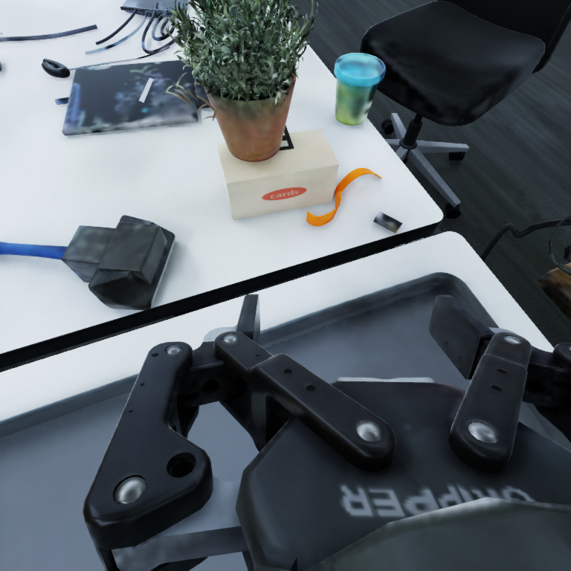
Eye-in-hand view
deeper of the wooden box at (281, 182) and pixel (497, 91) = pixel (497, 91)
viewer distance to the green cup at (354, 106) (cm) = 48
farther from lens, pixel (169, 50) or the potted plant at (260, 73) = pixel (169, 50)
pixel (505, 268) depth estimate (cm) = 128
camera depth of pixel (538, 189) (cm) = 151
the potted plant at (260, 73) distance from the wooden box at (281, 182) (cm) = 11
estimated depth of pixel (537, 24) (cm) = 109
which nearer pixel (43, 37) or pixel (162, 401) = pixel (162, 401)
